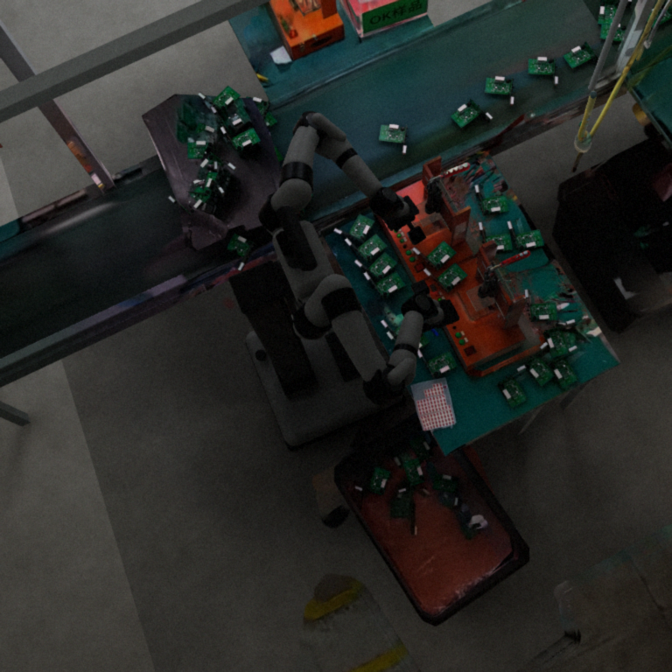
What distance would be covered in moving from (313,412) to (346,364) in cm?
21.8

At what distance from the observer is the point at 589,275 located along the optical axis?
11.230 ft

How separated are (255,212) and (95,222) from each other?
54.9 centimetres

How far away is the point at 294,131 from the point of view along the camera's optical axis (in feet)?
8.25

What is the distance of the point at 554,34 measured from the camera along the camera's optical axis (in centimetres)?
305.6

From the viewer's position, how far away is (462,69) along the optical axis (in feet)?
9.99

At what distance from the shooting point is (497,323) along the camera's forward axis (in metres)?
2.77

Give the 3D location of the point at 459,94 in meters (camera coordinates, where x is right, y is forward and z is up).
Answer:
(0.410, 3.021, 0.802)

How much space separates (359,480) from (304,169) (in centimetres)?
130.5

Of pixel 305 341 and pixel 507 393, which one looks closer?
pixel 507 393

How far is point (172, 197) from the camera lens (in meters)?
2.90

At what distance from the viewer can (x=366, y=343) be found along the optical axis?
2.21 metres

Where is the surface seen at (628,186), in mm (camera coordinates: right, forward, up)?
(1082, 3370, 552)

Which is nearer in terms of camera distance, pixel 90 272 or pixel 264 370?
pixel 90 272

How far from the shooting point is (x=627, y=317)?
128.59 inches

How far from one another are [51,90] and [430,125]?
1479mm

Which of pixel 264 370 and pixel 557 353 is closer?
pixel 557 353
